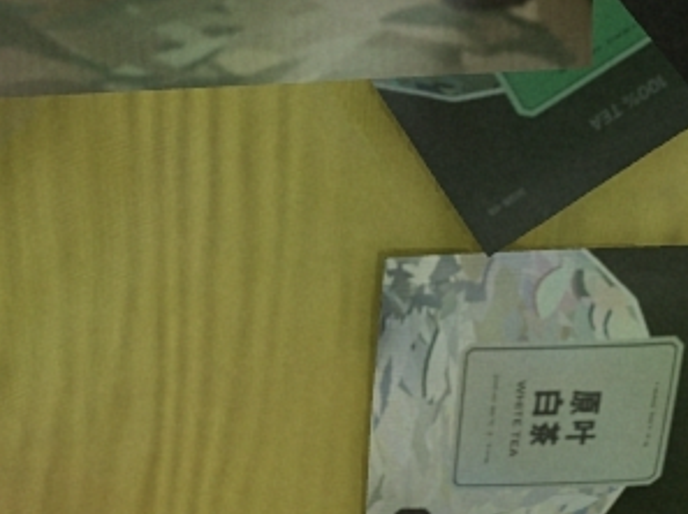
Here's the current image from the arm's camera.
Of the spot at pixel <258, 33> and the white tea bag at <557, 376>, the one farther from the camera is the white tea bag at <557, 376>.
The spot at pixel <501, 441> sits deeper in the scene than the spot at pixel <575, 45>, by 143 millimetres.
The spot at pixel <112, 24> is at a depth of 117 millimetres.
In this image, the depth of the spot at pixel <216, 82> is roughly 119 millimetres.
